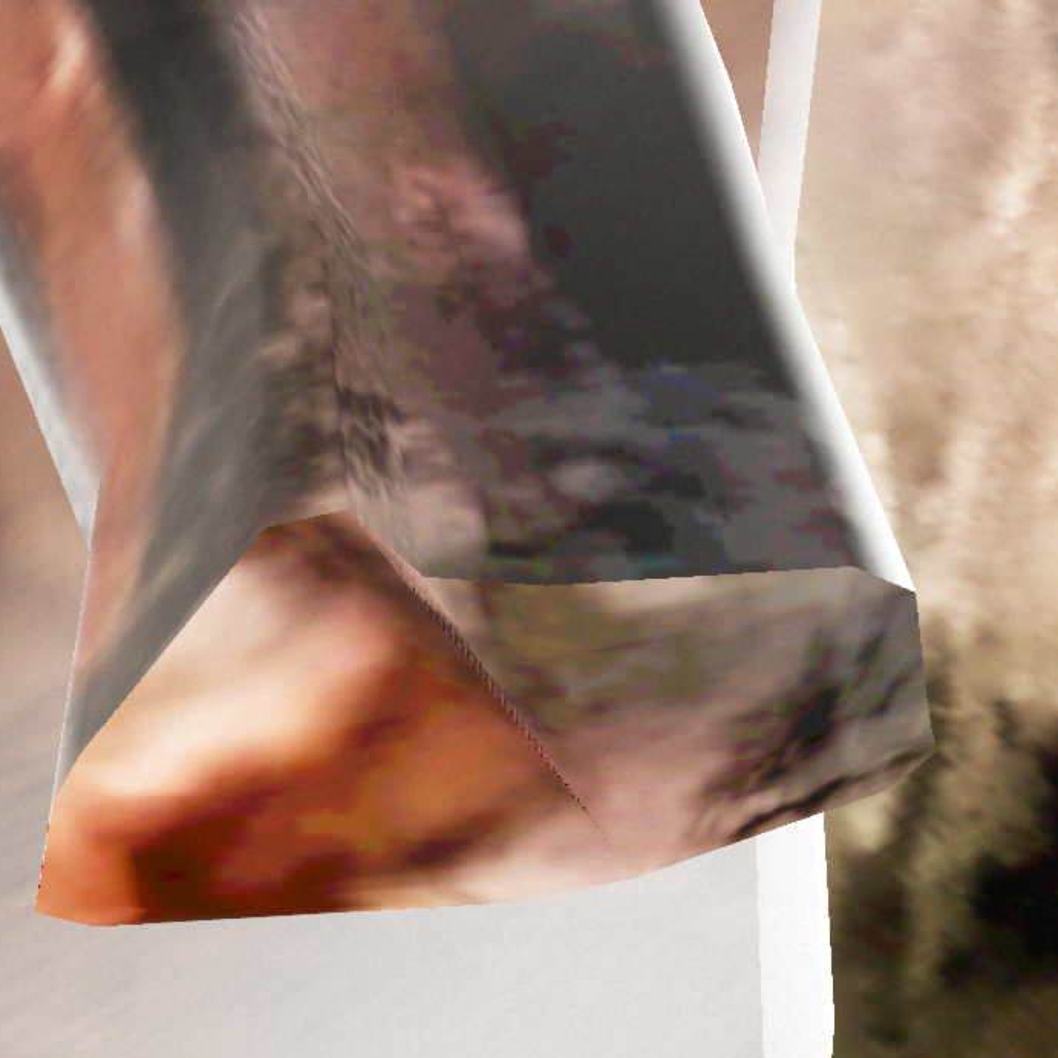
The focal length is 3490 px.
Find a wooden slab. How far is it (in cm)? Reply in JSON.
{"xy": [640, 577], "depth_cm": 31.7}
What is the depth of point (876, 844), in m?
1.498
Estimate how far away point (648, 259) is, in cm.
34.7
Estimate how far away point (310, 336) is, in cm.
33.5
